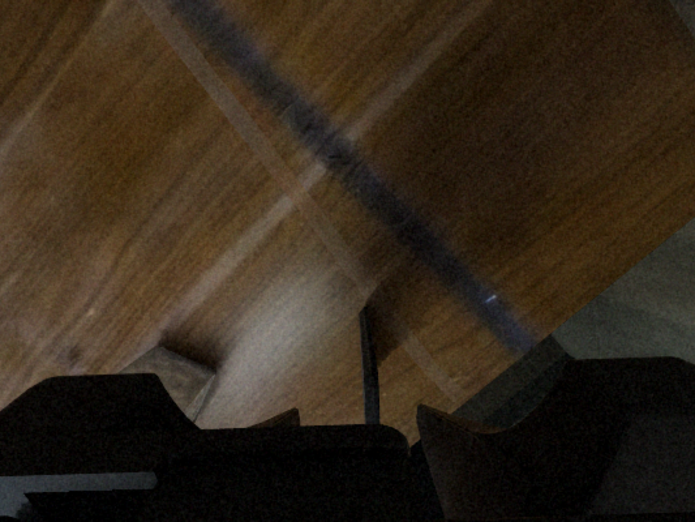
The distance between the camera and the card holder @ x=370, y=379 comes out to 14 cm.
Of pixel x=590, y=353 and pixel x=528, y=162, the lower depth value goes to pixel x=528, y=162.
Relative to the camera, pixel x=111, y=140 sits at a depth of 21 cm.
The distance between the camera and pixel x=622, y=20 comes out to 19 cm.
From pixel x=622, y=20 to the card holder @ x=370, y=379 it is 28 cm.
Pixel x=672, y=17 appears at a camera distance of 19 cm.
